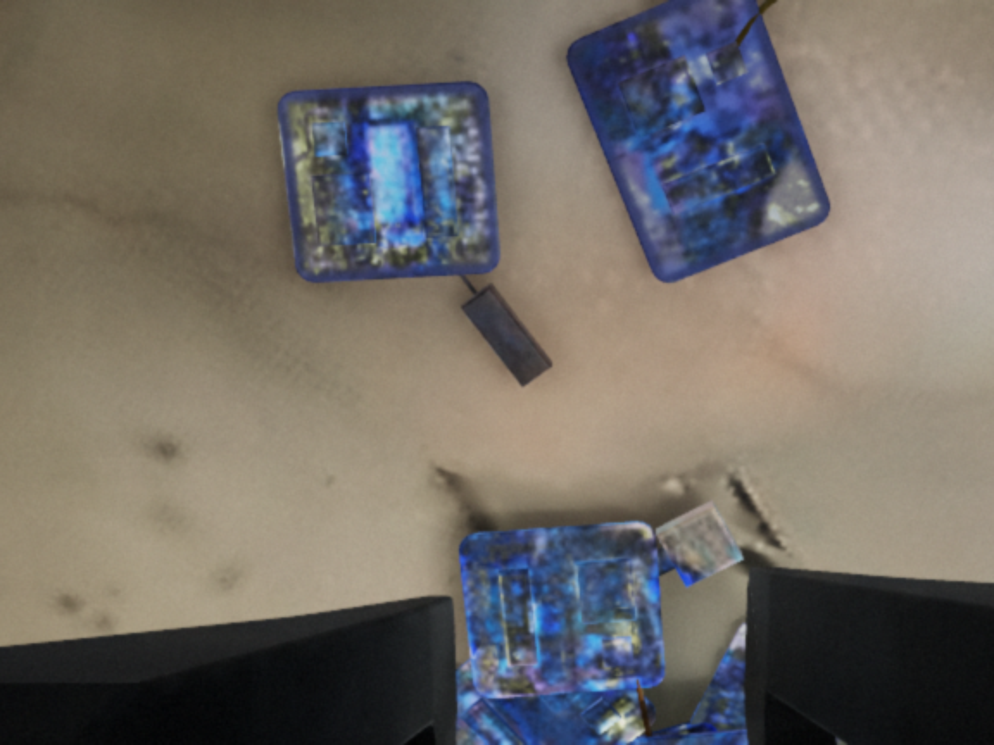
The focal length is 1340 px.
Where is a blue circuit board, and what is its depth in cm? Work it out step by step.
Location: (363, 164)
Edge pixels: (295, 266), (496, 217)
Apparent span = √((496 − 295)² + (266 − 217)²) = 207 px
Actual span ≈ 3.3 cm
Depth = focal length × actual span ÷ apparent span = 1340 × 3.3 ÷ 207 = 21.4 cm
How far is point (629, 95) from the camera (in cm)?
20.5
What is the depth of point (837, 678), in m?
0.08
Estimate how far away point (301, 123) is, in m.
0.21
